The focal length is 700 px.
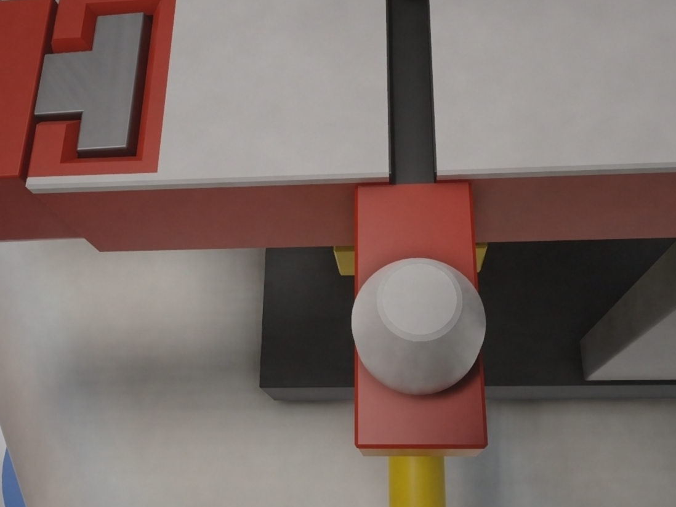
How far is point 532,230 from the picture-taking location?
6.9 centimetres

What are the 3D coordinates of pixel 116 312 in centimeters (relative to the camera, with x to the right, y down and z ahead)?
(-5.3, 1.4, 16.8)

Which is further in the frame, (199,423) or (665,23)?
(199,423)

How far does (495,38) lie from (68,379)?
138mm

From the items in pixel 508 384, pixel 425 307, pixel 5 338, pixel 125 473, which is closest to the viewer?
pixel 425 307

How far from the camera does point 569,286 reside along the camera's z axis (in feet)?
0.459

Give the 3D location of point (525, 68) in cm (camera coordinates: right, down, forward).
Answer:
(1.6, -1.6, 6.1)

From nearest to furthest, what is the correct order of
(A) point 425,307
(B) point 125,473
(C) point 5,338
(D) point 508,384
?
(A) point 425,307 < (D) point 508,384 < (B) point 125,473 < (C) point 5,338

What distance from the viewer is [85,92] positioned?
0.212 feet

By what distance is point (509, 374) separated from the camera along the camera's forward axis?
135 mm

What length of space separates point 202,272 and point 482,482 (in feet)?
0.261

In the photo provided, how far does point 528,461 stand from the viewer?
14.5 centimetres

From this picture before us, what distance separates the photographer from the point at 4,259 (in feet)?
0.588

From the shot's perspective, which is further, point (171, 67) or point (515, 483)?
point (515, 483)

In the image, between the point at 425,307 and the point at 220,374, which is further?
the point at 220,374

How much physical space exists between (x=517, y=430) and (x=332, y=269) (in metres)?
0.052

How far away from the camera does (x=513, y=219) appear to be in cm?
6.7

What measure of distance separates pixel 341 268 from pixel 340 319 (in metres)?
0.036

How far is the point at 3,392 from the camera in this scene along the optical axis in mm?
176

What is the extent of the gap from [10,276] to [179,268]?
4.6 cm

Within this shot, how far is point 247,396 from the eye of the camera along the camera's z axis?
15.7 cm

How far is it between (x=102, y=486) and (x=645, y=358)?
117mm

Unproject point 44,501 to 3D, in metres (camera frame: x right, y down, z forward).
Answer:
(-0.070, 0.059, 0.164)
